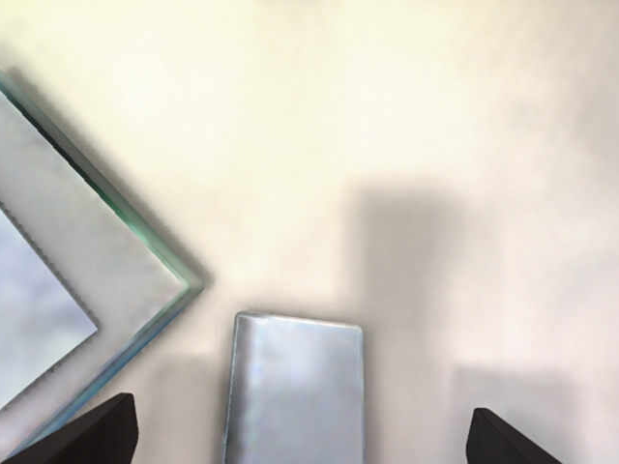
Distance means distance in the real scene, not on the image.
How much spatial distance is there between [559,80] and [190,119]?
0.127 metres

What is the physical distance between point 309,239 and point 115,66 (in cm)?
8.7

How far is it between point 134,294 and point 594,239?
0.144 metres

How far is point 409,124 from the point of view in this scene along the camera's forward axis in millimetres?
144

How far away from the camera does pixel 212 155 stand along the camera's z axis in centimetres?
14.2

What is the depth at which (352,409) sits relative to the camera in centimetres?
12.4

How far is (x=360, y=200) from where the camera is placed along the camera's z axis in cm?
14.0

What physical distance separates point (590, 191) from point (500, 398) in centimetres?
7.5

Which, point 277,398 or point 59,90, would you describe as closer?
point 277,398

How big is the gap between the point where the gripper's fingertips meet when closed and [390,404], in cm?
4.2

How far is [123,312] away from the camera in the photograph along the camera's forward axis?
116 mm

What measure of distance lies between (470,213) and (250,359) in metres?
0.084

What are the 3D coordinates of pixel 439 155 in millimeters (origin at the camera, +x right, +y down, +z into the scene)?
(44, -26, 143)

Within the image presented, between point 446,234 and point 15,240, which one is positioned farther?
point 446,234

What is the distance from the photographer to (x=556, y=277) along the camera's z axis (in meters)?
0.138

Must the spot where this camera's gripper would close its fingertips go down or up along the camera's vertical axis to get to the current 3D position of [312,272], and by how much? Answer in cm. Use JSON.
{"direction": "up", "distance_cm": 3.2}

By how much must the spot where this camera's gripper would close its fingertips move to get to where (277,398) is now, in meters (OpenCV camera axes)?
(-0.008, 0.003, 0.022)

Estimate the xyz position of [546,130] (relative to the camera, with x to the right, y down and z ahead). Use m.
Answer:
(0.081, -0.034, 0.144)

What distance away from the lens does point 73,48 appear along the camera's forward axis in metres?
0.146

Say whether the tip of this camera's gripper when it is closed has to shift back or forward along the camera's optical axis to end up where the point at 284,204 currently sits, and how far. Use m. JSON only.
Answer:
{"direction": "forward", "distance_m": 0.038}

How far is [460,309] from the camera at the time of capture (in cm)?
13.6

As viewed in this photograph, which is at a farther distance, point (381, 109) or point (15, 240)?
point (381, 109)

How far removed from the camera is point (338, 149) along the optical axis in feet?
0.468

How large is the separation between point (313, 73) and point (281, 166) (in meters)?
0.034

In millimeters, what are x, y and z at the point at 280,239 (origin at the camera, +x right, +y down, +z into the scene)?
(-9, 2, 139)
